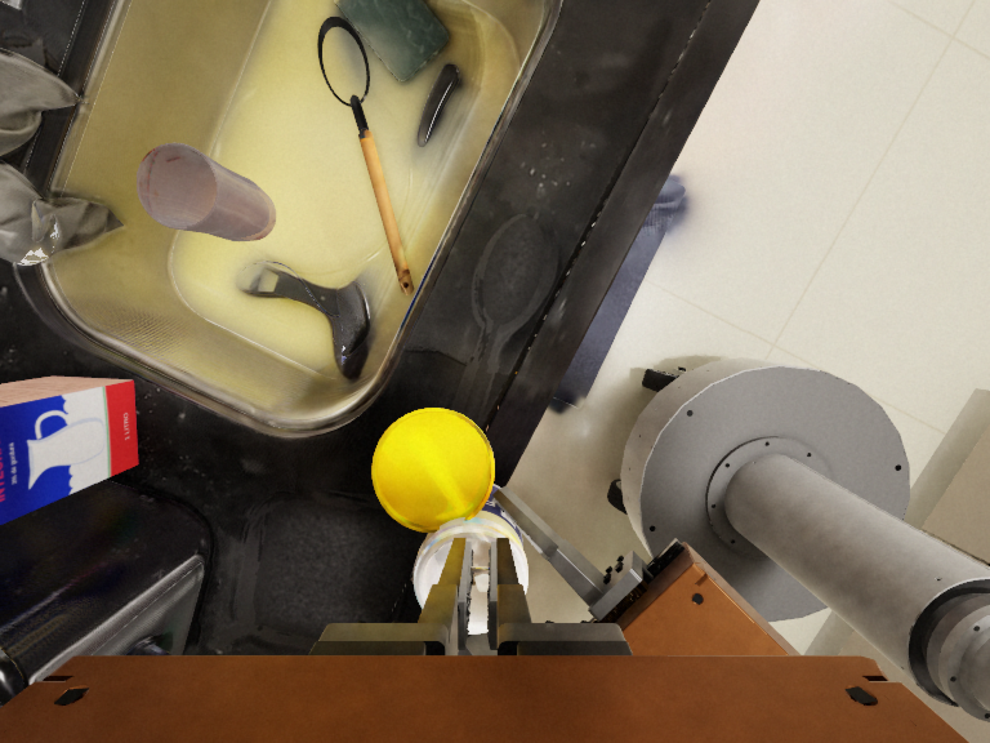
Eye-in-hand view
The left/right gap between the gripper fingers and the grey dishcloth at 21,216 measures 356 millimeters to the left.
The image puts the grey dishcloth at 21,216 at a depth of 361 millimeters.
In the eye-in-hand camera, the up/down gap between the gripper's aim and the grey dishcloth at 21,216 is 168 millimeters up.
